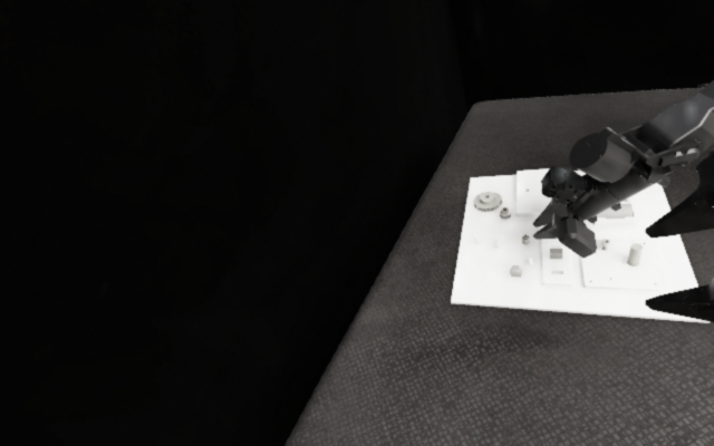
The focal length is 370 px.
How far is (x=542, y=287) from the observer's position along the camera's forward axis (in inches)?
26.73

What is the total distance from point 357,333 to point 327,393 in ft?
0.405

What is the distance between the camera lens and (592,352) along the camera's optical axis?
1.900 ft

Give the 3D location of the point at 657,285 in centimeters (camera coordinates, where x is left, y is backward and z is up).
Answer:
(-49.1, -60.7, -10.3)

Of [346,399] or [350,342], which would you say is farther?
[350,342]

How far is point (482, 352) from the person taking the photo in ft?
2.081

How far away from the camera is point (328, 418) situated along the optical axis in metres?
0.636

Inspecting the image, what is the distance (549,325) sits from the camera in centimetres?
63.2

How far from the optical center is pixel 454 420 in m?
0.572

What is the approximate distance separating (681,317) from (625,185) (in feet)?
0.719

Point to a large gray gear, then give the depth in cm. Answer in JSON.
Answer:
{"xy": [495, 201], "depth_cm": 86.0}

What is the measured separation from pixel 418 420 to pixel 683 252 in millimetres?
537

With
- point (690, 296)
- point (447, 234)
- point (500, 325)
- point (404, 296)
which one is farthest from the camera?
point (447, 234)

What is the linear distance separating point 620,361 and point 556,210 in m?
0.271

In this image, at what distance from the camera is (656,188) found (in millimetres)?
754

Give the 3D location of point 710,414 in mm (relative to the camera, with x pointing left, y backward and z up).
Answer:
(-458, -482, -248)

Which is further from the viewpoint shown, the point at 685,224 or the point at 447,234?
the point at 447,234

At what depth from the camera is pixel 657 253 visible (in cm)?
65.5
